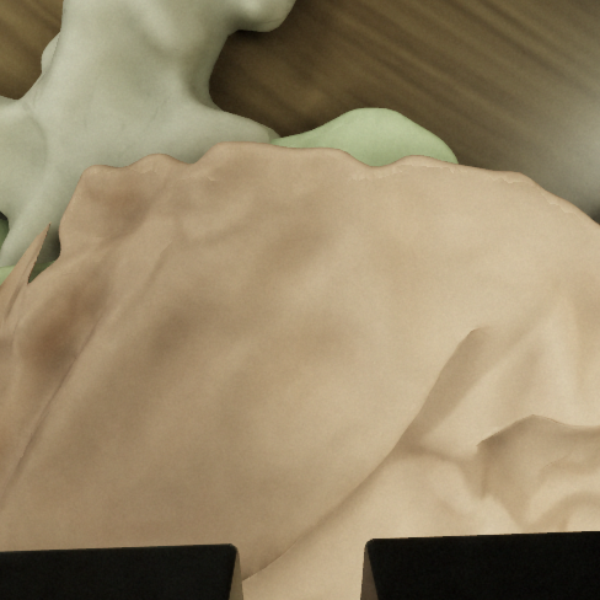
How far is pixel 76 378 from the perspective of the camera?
18.6cm

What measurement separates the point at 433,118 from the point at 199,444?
0.168 m

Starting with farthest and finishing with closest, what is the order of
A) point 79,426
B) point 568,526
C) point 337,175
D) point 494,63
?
point 494,63 → point 568,526 → point 337,175 → point 79,426

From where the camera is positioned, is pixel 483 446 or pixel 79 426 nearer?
pixel 79 426

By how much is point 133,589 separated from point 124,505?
13.6 centimetres

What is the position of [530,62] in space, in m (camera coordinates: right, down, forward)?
(0.089, -0.091, 0.275)

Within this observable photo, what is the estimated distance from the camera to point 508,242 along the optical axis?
0.214 metres

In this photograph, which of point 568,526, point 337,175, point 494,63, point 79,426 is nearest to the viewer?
point 79,426

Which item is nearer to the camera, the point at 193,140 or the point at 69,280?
the point at 69,280

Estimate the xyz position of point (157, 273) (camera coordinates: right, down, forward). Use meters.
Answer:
(-0.036, -0.007, 0.186)

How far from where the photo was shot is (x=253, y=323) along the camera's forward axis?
0.183 m

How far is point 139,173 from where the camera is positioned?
0.218 meters

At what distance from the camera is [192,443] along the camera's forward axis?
176mm

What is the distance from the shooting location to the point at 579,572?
0.155 feet

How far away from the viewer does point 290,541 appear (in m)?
0.178

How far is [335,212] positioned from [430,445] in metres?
0.076

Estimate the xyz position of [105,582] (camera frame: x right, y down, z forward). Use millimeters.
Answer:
(-12, 18, 47)

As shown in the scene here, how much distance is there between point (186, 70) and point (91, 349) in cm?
10.9

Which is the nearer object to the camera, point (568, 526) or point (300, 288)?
point (300, 288)

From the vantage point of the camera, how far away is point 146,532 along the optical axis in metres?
0.174

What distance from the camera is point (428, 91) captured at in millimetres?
281

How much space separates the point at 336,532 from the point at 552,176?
0.162 meters

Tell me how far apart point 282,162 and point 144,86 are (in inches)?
2.98
